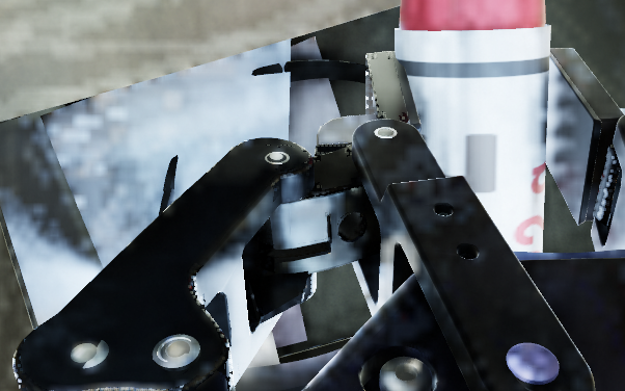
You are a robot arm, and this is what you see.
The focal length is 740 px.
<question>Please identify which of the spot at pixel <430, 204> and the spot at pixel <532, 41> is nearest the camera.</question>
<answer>the spot at pixel <430, 204></answer>
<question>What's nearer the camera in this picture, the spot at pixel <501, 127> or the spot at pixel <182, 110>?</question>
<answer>the spot at pixel <501, 127></answer>
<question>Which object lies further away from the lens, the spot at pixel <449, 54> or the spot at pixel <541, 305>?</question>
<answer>the spot at pixel <449, 54></answer>
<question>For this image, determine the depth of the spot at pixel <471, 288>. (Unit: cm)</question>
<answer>8 cm</answer>
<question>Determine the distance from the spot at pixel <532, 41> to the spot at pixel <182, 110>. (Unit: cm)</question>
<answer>31 cm</answer>
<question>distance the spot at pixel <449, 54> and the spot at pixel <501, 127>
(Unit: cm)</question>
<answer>2 cm</answer>
